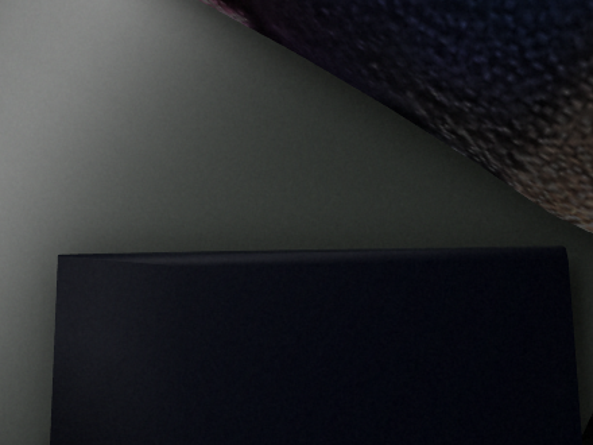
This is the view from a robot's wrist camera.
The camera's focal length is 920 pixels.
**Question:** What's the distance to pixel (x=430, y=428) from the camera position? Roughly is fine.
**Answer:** about 11cm

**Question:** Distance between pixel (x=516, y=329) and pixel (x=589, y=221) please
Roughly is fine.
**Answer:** about 2cm

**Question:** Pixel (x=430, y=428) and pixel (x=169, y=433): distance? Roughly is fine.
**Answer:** about 3cm

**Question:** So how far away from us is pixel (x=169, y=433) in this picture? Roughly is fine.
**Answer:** about 11cm

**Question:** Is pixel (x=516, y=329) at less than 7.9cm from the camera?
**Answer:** nope

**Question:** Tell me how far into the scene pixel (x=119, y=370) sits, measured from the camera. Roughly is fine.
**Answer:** about 11cm

